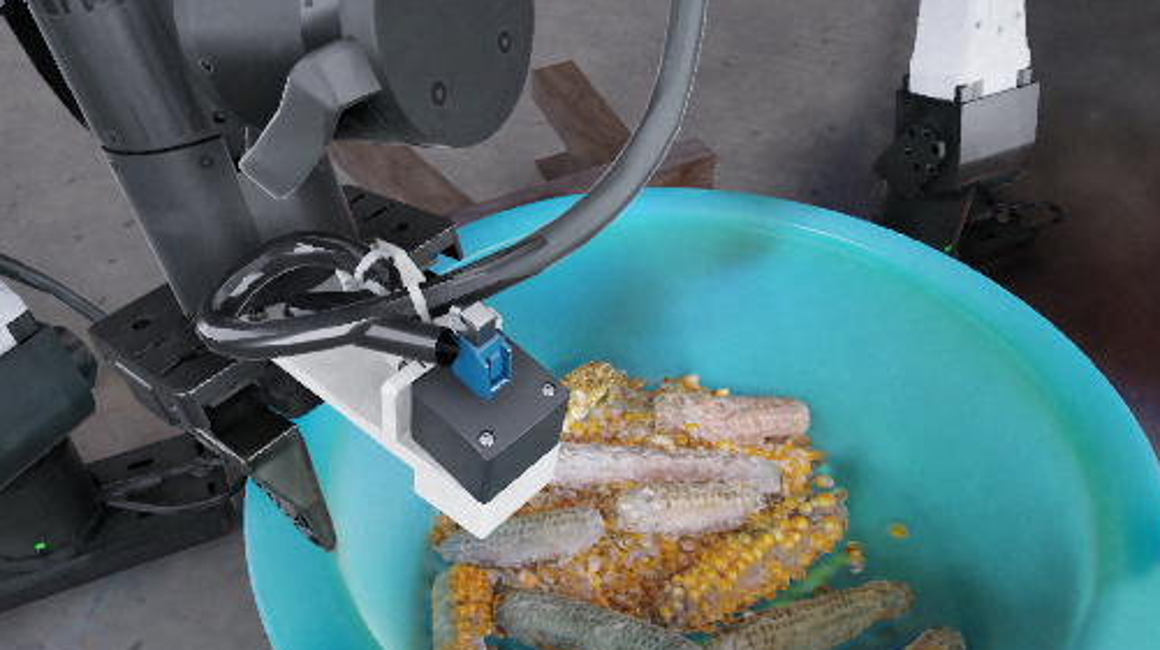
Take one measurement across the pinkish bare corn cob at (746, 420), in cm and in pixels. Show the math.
Actual span ≈ 8.0 cm
Edges: (685, 420), (810, 420)
Span in pixels = 810 - 685 = 125 px
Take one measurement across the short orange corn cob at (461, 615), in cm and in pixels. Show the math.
Actual span ≈ 3.1 cm
Edges: (432, 615), (490, 615)
Span in pixels = 490 - 432 = 58 px
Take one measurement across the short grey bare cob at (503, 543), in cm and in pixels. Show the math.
Actual span ≈ 9.2 cm
Edges: (439, 554), (603, 527)
Span in pixels = √((603 - 439)² + (554 - 527)²) = 166 px
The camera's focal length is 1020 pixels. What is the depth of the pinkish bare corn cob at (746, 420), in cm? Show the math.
Depth = focal length × actual span / span in pixels = 1020 × 8.0 / 125 = 65.3 cm
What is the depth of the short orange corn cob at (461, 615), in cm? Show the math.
Depth = focal length × actual span / span in pixels = 1020 × 3.1 / 58 = 54.5 cm
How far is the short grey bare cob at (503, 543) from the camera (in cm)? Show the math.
Depth = focal length × actual span / span in pixels = 1020 × 9.2 / 166 = 56.5 cm
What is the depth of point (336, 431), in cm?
48.3
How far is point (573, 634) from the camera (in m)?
0.51
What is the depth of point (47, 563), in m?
0.56
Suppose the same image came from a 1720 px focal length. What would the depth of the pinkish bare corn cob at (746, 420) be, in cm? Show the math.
Depth = focal length × actual span / span in pixels = 1720 × 8.0 / 125 = 110.1 cm
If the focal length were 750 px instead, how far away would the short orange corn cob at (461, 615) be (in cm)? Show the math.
Depth = focal length × actual span / span in pixels = 750 × 3.1 / 58 = 40.1 cm
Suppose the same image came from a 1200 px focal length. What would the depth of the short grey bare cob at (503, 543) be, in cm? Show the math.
Depth = focal length × actual span / span in pixels = 1200 × 9.2 / 166 = 66.5 cm
